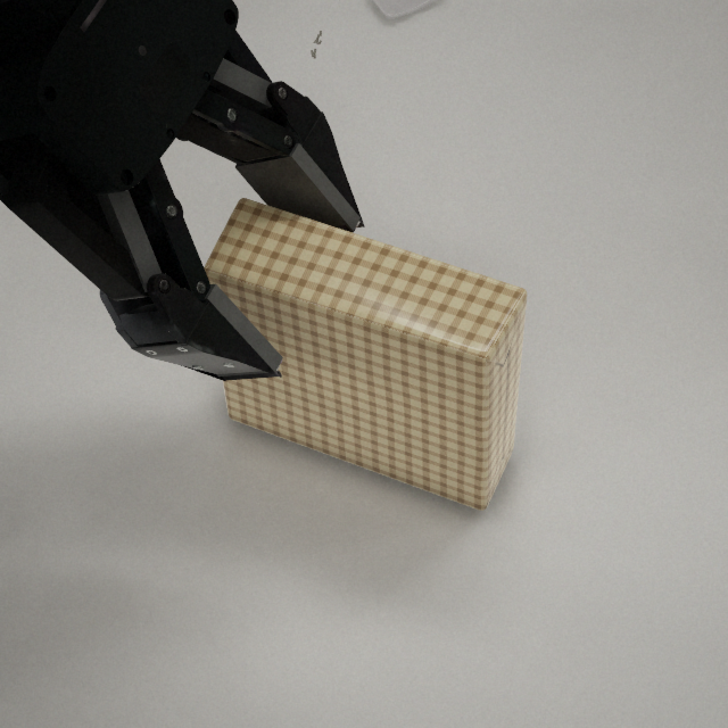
Prompt: How far away from the viewer does the beige checkered block at (371, 391) sit? Answer in a sentence.
Response: The beige checkered block at (371, 391) has a depth from the camera of 63.5 cm.

Prompt: In terms of distance to the camera, which is greater: the surface at (248, 308) or the surface at (625, 238)? Answer in a sentence.
Response: Between the surface at (248, 308) and the surface at (625, 238), the greater distance from the camera belongs to the surface at (625, 238).

Prompt: When you look at this picture and think about how far things are from the camera, which would you say is nearer, the surface at (724, 431) or the surface at (264, 61)? Answer in a sentence.
Response: Between the surface at (724, 431) and the surface at (264, 61), the lens is nearest to the surface at (724, 431).

Prompt: Quick one: the surface at (453, 705) nearer the lens than the surface at (404, 239)?
Response: Yes

Prompt: Estimate depth: the surface at (371, 429). Answer in a sentence.
Response: Measured from the camera, the surface at (371, 429) is 65.7 cm away.

